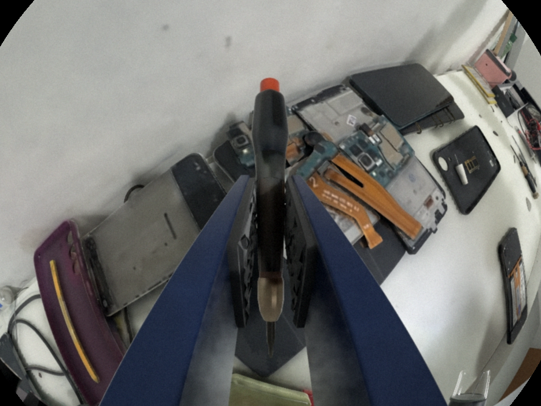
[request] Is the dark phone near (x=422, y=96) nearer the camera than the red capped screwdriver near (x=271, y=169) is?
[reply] Nope.
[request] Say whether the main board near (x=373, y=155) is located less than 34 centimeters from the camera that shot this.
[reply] Yep.
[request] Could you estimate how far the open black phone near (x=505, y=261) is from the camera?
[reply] 14.4 centimeters, roughly.
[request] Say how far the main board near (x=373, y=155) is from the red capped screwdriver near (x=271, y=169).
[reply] Around 11.1 centimeters, point to point.
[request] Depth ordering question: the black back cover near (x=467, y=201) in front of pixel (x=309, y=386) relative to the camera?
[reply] Nope.
